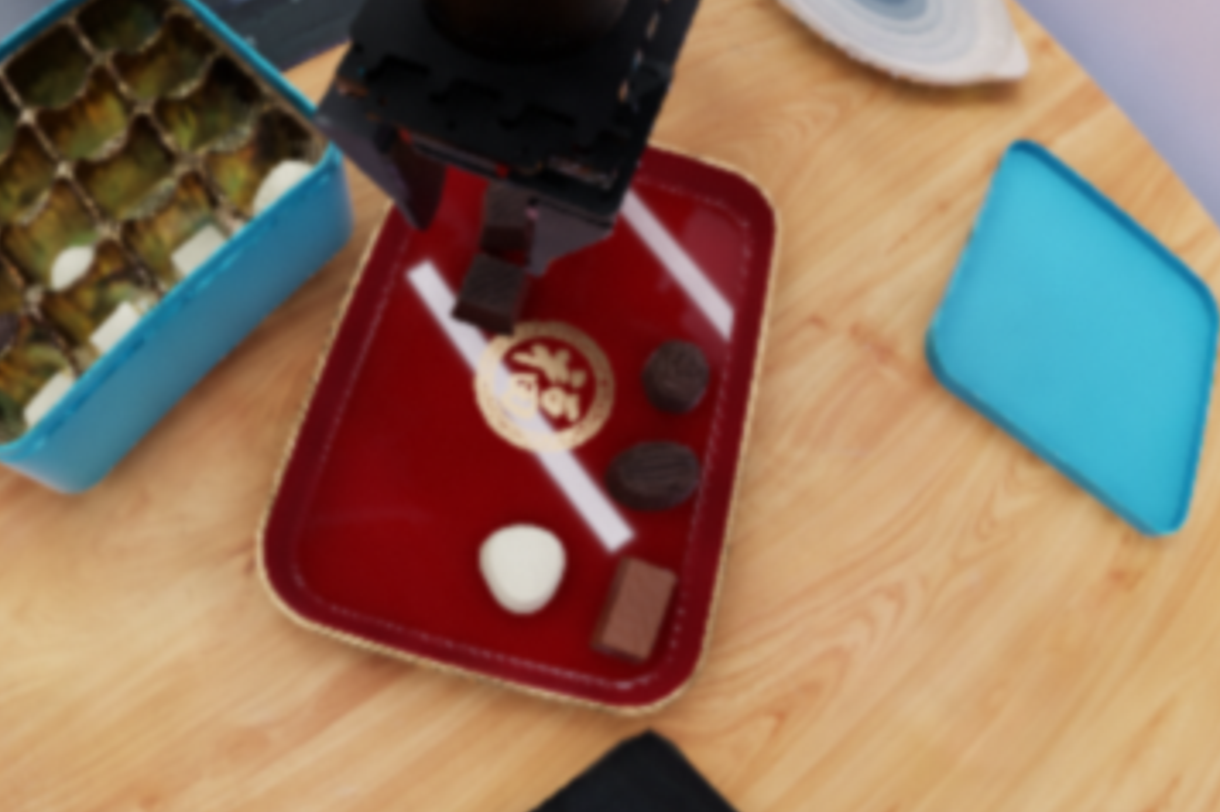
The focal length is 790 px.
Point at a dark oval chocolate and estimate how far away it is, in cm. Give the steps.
Location: (656, 474)
Edge pixels: (603, 476), (698, 476)
Span in pixels = 698 - 603 = 95 px
Real span ~ 3.6 cm
Depth = focal length * real span / span in pixels = 790 * 3.6 / 95 = 29.9 cm
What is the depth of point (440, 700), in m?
0.26
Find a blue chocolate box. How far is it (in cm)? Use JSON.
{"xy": [166, 378], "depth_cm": 26.0}
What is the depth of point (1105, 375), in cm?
38.2
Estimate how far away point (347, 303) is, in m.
0.29
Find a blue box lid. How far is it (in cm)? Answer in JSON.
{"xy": [1091, 327], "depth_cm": 39.3}
